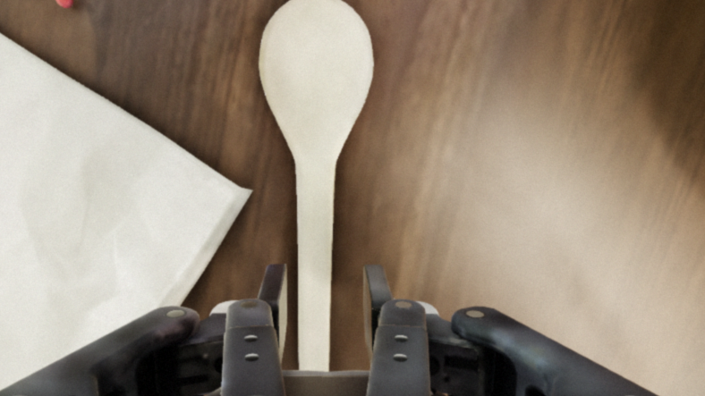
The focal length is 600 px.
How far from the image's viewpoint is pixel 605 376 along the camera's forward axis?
0.410 ft

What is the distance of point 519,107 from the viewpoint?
215 millimetres

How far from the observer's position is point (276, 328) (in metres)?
0.17

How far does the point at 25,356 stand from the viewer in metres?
0.22

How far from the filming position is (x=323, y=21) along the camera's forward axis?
199 mm

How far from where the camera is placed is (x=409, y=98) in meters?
0.21

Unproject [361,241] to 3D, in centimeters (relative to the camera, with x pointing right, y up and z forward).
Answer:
(0.3, -1.6, 22.3)

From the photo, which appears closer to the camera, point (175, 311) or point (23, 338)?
point (175, 311)

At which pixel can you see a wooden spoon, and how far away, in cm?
(315, 108), 21.0 cm

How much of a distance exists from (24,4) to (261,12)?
81 mm

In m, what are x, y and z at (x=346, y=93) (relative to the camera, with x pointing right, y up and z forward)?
(-0.002, 0.036, 0.207)

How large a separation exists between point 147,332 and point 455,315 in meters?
0.08

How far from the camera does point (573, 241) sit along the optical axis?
22.6 centimetres

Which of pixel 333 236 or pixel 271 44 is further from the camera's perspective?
pixel 333 236

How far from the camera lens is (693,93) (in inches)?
8.52

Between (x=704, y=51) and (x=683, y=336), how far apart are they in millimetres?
106

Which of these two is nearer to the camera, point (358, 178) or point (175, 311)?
point (175, 311)
